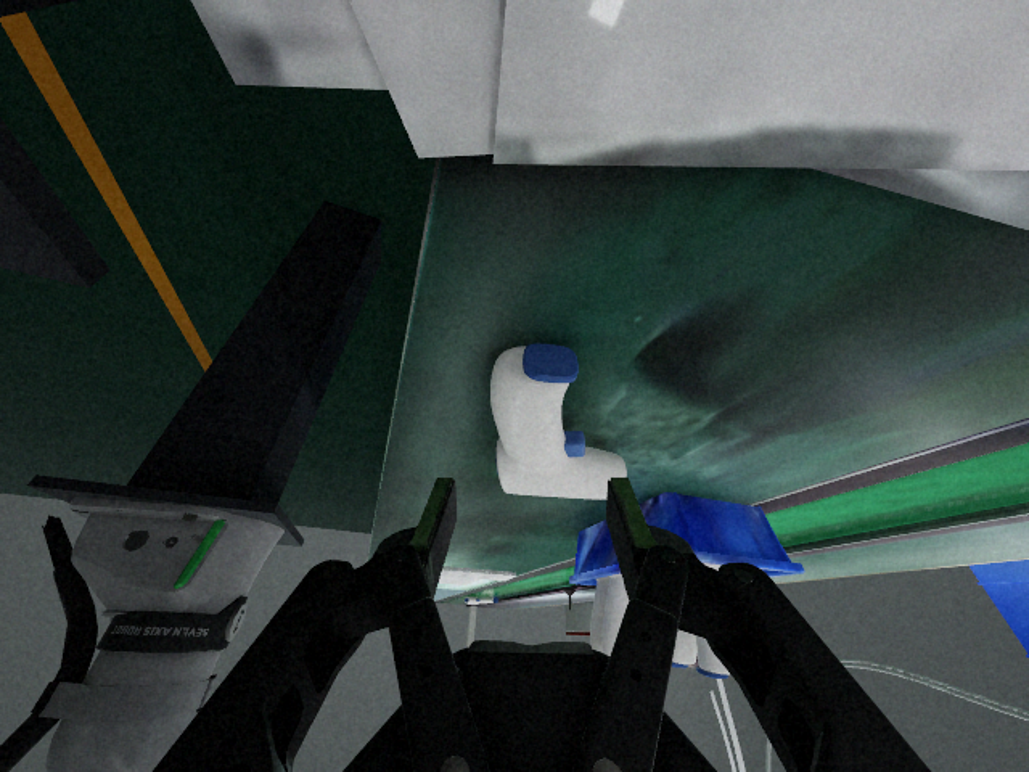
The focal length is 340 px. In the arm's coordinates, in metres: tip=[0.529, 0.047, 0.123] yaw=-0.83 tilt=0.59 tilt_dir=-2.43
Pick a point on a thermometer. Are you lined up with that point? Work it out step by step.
Thermometer: pixel (528, 394)
Where the gripper would land: (531, 427)
Error right in the image ≈ -0.001 m
Error up in the image ≈ 0.028 m
Image right, in the arm's axes = (cos(yaw), sin(yaw)) = (cos(-0.83), sin(-0.83)) = (0.675, -0.738)
Image up, in the arm's axes = (-sin(yaw), cos(yaw)) = (0.738, 0.675)
Move = error right × image right + error up × image up = -0.001 × (0.675, -0.738) + 0.028 × (0.738, 0.675) = (0.020, 0.020) m
New position = tip + move = (0.529, 0.047) + (0.020, 0.020) = (0.549, 0.067) m
Length of the move = √(0.020² + 0.020²) = 0.028 m
Lined up (within 0.02 m)? 0.028 ≥ 0.02, so no
